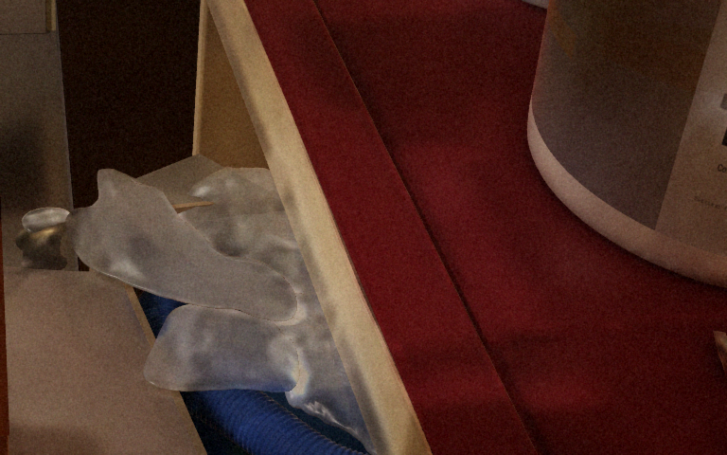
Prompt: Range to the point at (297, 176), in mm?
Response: 877 mm

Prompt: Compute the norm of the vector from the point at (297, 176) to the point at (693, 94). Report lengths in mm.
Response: 251 mm

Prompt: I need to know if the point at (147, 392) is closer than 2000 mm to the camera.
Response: yes

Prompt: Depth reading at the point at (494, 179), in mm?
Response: 873 mm

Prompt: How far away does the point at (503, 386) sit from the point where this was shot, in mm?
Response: 713 mm

